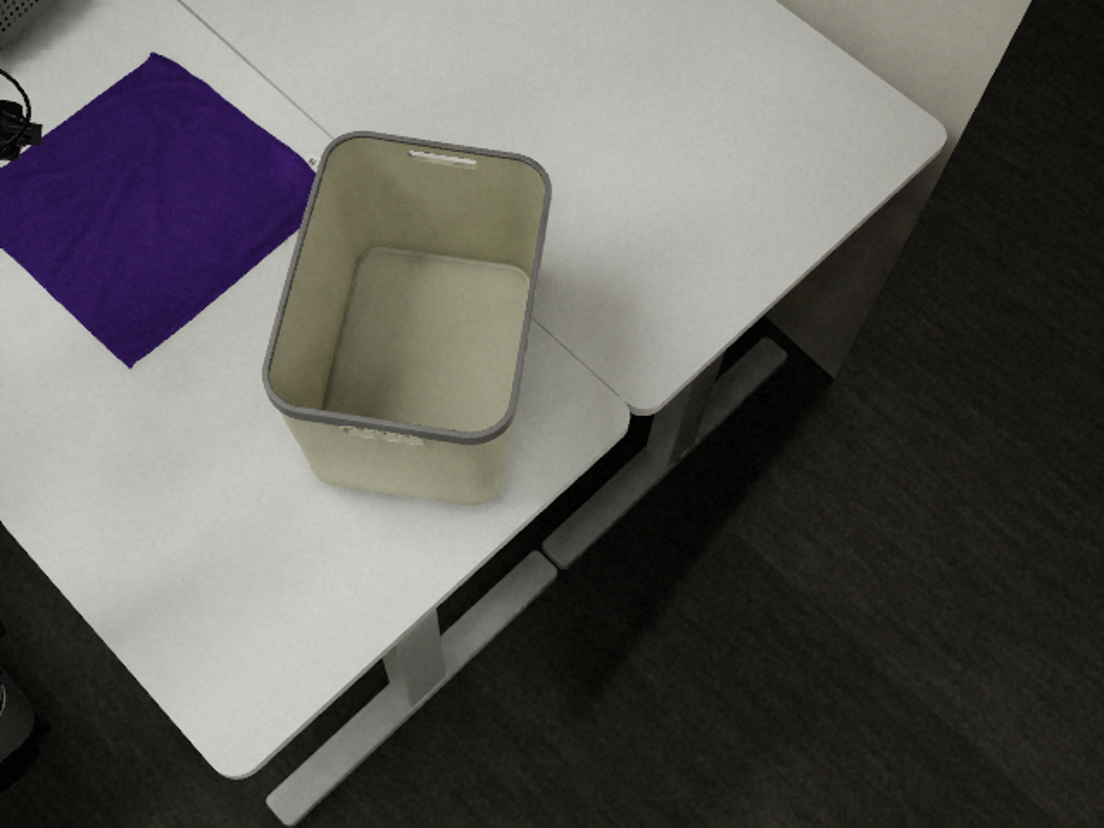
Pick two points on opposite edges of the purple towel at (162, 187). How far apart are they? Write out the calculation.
True size ≈ 33.3 cm
Edge pixels: (44, 287), (246, 117)
Size in the image = √((246 − 44)² + (287 − 117)²) = 264 px
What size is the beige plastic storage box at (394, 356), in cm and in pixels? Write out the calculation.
True size ≈ 38.7 cm
Edge pixels: (372, 491), (431, 139)
Size in the image = √((431 − 372)² + (491 − 139)²) = 357 px
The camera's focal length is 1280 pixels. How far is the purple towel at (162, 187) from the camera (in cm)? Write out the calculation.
Distance from the camera = focal length × true size / size in the image = 1280 × 33.3 / 264 = 161.5 cm
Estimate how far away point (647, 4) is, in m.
1.748
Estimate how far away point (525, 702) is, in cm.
207.1
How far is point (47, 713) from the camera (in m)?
2.033
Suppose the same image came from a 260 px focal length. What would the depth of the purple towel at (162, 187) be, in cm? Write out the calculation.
Distance from the camera = focal length × true size / size in the image = 260 × 33.3 / 264 = 32.8 cm
